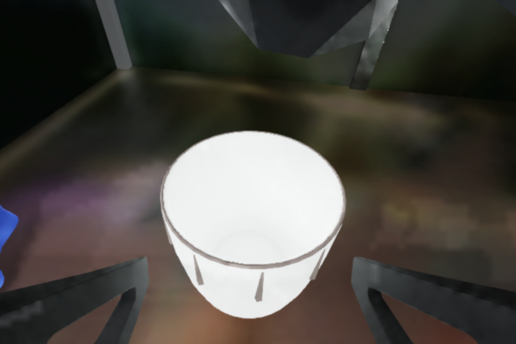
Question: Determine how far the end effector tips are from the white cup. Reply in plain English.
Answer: The white cup lies roughly 6 cm from the fingertips.

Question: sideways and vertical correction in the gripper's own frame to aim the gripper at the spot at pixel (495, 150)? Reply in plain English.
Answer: The sideways and vertical offset from the gripper's axis to the spot at pixel (495, 150) is 26 cm right and 4 cm up.

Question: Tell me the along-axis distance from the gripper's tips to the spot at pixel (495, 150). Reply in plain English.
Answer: Moving straight along its axis, the tool tip reaches the level of the spot at pixel (495, 150) after 15 cm.

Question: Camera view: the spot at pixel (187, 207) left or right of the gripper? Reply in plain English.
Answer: Relative to the end effector, the spot at pixel (187, 207) falls on the left.

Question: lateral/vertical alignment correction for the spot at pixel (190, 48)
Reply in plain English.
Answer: The planar move that aligns the end effector with the spot at pixel (190, 48) is 8 cm left and 17 cm up.

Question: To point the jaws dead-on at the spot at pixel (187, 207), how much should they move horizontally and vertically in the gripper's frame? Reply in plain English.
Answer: The alignment correction needed for the spot at pixel (187, 207) in the gripper's frame is 3 cm left and 2 cm up.

